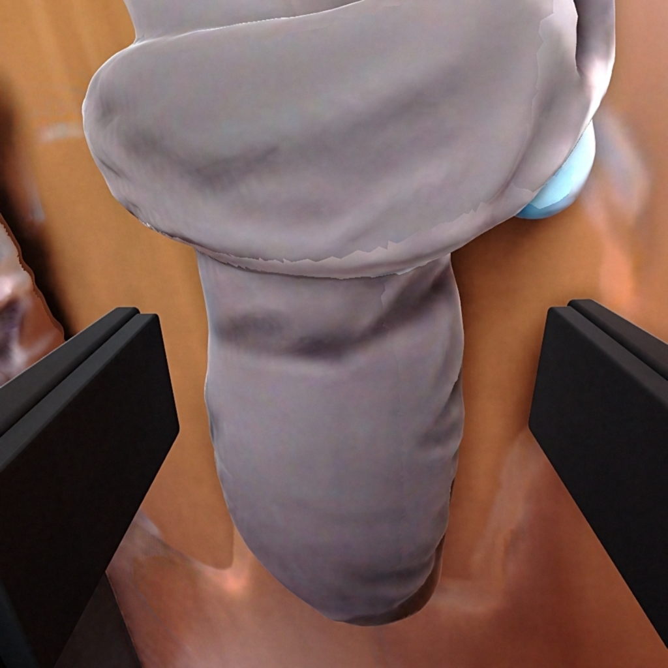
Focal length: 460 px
For the spot at pixel (x=518, y=593) versus the spot at pixel (x=556, y=269), the deeper object is the spot at pixel (x=518, y=593).
In this image, the depth of the spot at pixel (x=335, y=333) is roughly 6.0 cm.
Seen from the camera, the spot at pixel (x=625, y=225) lies at a depth of 7.4 cm.
Seen from the camera, the spot at pixel (x=203, y=312) lies at a depth of 12.0 cm.
The spot at pixel (x=288, y=423) is at a depth of 6.5 cm.
From the lens, the spot at pixel (x=331, y=535) is about 7.2 cm away.
The real-world distance between the spot at pixel (x=556, y=269) and the spot at pixel (x=625, y=225) is approximately 1.2 cm.
